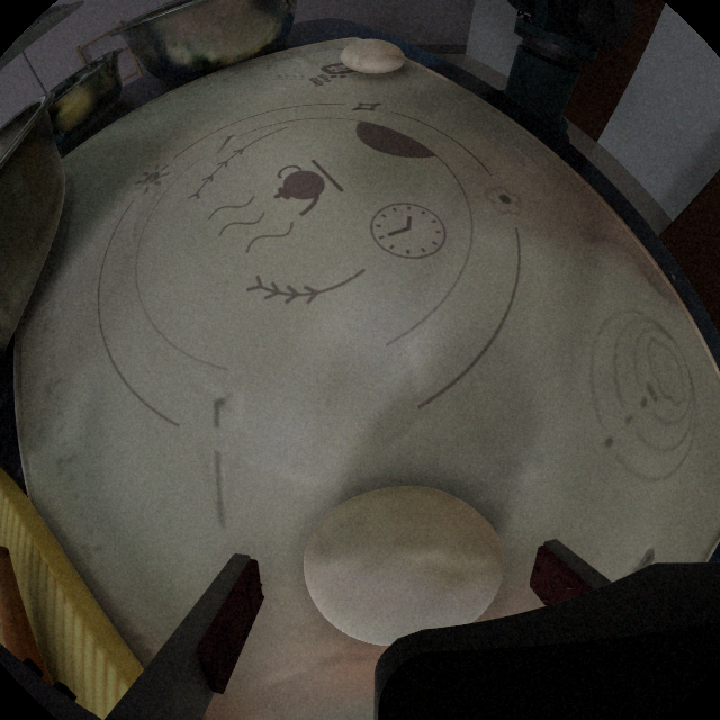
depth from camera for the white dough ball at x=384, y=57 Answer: 20.6cm
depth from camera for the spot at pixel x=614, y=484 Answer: 11.4cm
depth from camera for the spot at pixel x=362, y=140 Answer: 18.7cm
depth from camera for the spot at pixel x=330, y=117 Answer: 19.9cm
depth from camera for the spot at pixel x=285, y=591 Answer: 10.4cm
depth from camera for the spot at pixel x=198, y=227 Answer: 16.3cm
